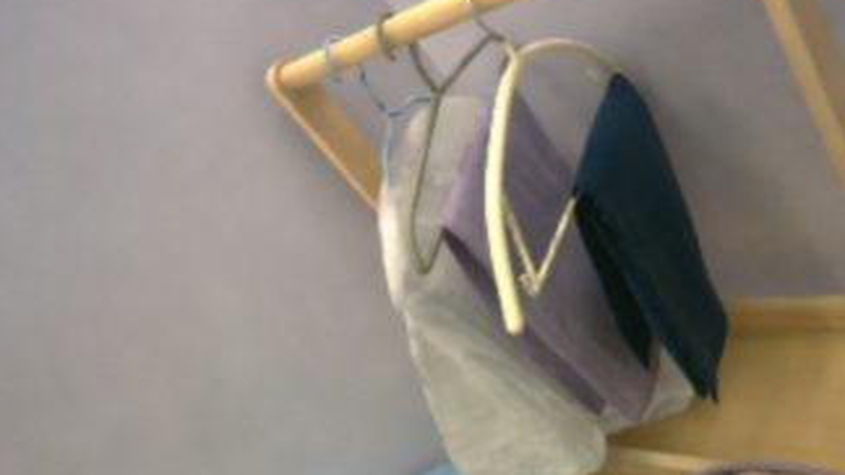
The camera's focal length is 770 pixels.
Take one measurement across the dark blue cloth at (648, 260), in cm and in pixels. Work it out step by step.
True span ≈ 29.7 cm
Endpoints: (594, 117), (699, 396)
Span in the image = √((699 - 594)² + (396 - 117)²) = 298 px
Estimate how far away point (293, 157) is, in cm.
86.0
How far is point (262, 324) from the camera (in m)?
0.834
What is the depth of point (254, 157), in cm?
82.9
